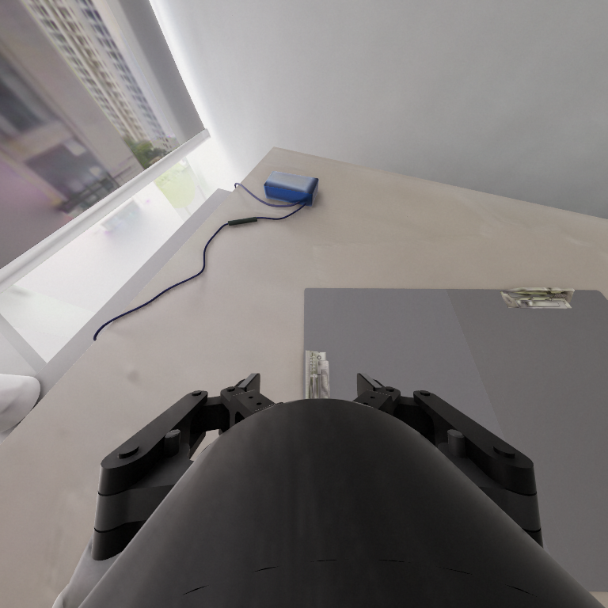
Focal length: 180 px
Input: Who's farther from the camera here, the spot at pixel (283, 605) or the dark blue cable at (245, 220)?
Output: The dark blue cable at (245, 220)
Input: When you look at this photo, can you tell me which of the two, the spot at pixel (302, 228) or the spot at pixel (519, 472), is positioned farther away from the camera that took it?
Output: The spot at pixel (302, 228)
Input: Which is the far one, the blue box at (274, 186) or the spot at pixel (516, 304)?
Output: The blue box at (274, 186)
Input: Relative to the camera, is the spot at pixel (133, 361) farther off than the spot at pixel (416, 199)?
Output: No
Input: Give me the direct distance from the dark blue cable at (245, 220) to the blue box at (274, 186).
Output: ~3.8 inches
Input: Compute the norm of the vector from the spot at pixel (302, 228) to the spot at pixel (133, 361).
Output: ~13.7 inches
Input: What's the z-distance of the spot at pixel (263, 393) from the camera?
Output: ~8.9 inches
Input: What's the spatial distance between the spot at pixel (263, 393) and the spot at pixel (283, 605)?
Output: ~9.5 inches
